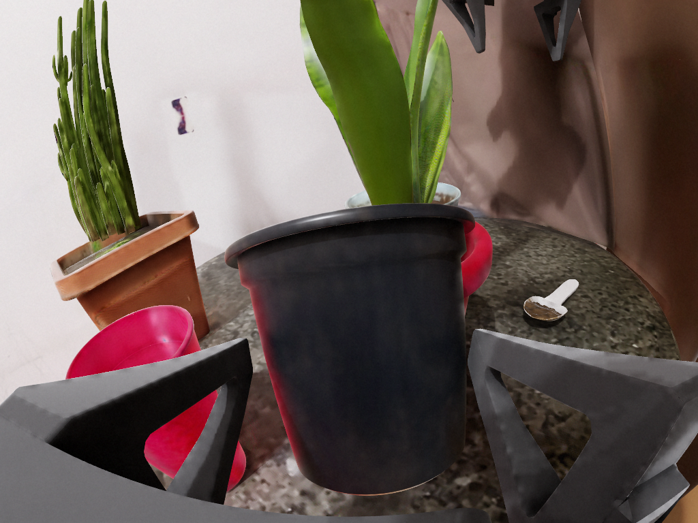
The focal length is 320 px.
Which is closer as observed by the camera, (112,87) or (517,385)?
(517,385)

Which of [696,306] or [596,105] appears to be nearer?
[696,306]

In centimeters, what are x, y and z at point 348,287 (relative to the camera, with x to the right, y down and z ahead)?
(0.0, 0.7, 8.2)

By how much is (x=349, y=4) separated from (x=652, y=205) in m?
0.391

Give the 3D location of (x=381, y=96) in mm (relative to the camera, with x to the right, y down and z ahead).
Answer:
(16, -83, 144)

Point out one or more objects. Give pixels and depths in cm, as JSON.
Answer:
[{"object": "green snake plant", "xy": [360, 88], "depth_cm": 14.1}, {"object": "white scoop", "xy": [538, 305], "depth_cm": 29.3}, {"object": "square terracotta pot", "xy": [140, 256], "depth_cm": 26.3}]

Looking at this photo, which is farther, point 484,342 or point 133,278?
point 133,278

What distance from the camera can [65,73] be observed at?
0.206m

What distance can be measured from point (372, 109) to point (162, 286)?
28.4 centimetres

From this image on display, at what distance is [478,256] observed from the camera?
7.12 inches

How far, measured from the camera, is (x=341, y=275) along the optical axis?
0.271 feet

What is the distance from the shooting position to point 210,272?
0.556 meters

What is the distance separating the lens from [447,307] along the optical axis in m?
0.091

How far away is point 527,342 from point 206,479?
9.1cm

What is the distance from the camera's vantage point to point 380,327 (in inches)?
3.23

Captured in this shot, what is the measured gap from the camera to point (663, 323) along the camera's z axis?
219 millimetres

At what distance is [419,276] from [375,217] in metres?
0.022

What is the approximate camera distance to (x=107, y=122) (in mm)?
266
